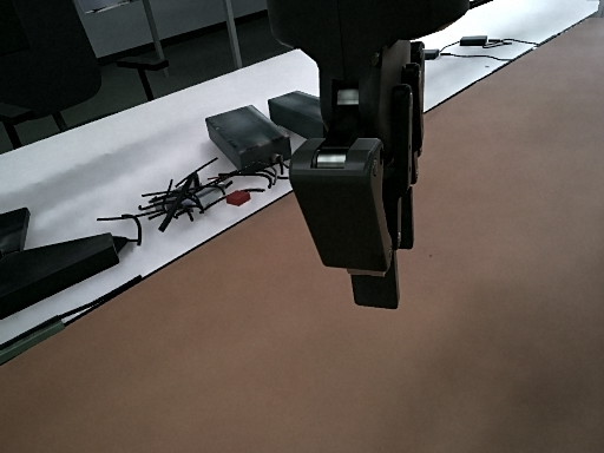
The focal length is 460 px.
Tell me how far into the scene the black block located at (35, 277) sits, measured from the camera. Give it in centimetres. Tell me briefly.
Looks like 64.8 cm.
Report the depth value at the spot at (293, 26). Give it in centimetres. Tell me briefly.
About 15.8 cm.
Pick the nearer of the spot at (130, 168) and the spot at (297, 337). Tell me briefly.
Going with the spot at (297, 337).
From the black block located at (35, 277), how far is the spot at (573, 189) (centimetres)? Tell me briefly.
82.0 cm or so.
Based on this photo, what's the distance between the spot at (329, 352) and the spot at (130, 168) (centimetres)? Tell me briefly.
Close to 67.8 cm.
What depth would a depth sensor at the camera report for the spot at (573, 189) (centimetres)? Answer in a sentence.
I'd say 74.0 cm.
